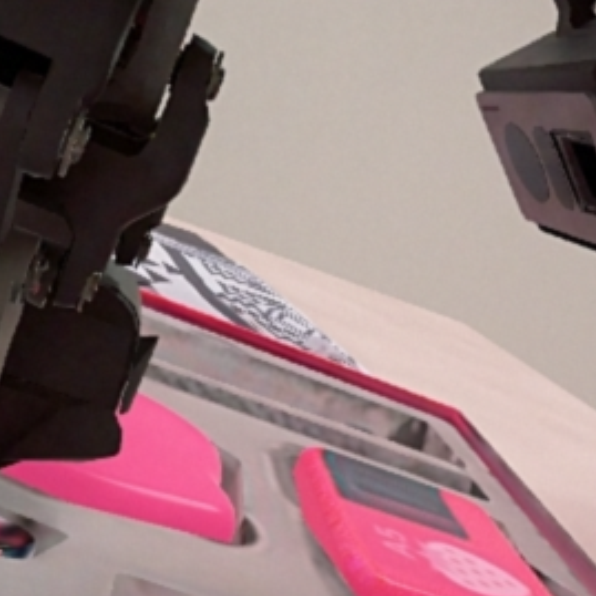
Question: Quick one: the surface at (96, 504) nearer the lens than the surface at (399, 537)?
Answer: yep

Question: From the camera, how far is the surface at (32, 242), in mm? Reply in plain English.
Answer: Somewhere near 132 millimeters.

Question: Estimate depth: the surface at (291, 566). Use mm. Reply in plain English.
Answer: About 208 millimeters.

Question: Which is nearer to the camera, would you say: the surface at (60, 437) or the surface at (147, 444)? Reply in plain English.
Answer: The surface at (60, 437), I think.

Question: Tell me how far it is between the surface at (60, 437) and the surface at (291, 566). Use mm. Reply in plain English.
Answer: It comes to 60 millimeters.

